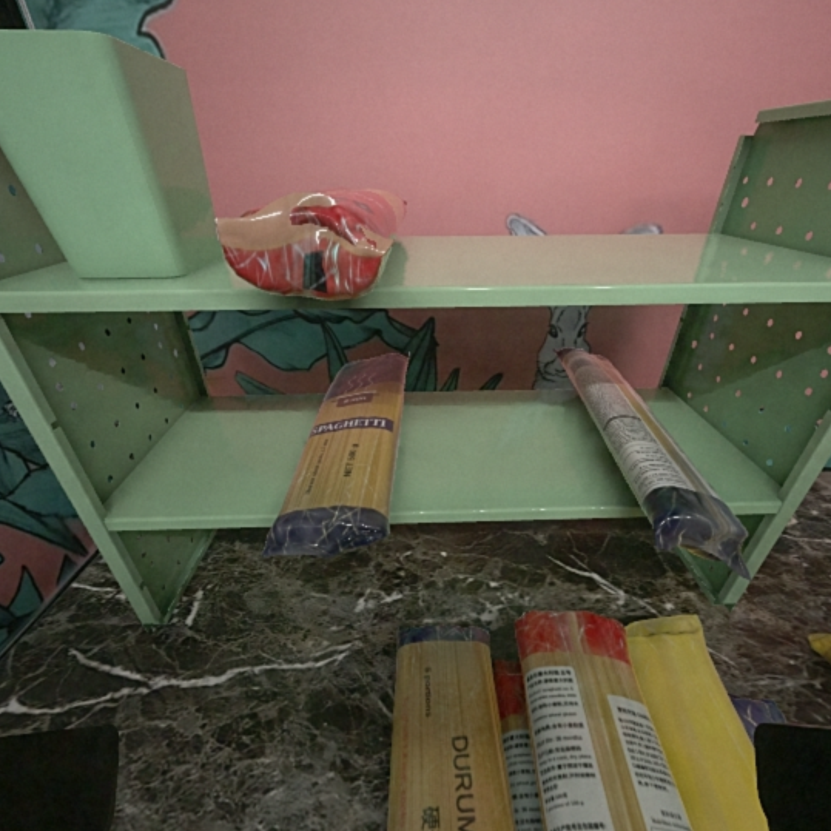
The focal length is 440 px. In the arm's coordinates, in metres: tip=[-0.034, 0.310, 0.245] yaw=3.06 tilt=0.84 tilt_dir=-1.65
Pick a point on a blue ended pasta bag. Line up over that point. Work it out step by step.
Blue ended pasta bag: at (447, 774)
Spot straight below the gripper: below the image
Offset right in the image ≈ 0.006 m
Offset up in the image ≈ 0.082 m
Image right, in the arm's axes = (cos(yaw), sin(yaw)) = (cos(3.06), sin(3.06)) = (-0.997, 0.082)
Image up, in the arm's axes = (-sin(yaw), cos(yaw)) = (-0.082, -0.997)
Move = offset right * image right + offset up * image up = 0.006 * (-0.997, 0.082) + 0.082 * (-0.082, -0.997) = (-0.013, -0.081) m
New position = tip + move = (-0.034, 0.310) + (-0.013, -0.081) = (-0.047, 0.229) m
Distance to move = sqrt((-0.013)^2 + (-0.081)^2) = 0.082 m
Already lined up (within 0.02 m)? 0.082 >= 0.02, so no
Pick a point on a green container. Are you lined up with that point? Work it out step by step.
Green container: at (65, 125)
Spot straight below the gripper: below the image
Offset right in the image ≈ -0.165 m
Offset up in the image ≈ 0.220 m
Image right, in the arm's axes = (cos(yaw), sin(yaw)) = (cos(3.06), sin(3.06)) = (-0.997, 0.082)
Image up, in the arm's axes = (-sin(yaw), cos(yaw)) = (-0.082, -0.997)
Move = offset right * image right + offset up * image up = -0.165 * (-0.997, 0.082) + 0.220 * (-0.082, -0.997) = (0.146, -0.233) m
New position = tip + move = (-0.034, 0.310) + (0.146, -0.233) = (0.112, 0.077) m
Distance to move = sqrt(0.146^2 + (-0.233)^2) = 0.275 m
Lined up (within 0.02 m)? 0.275 >= 0.02, so no
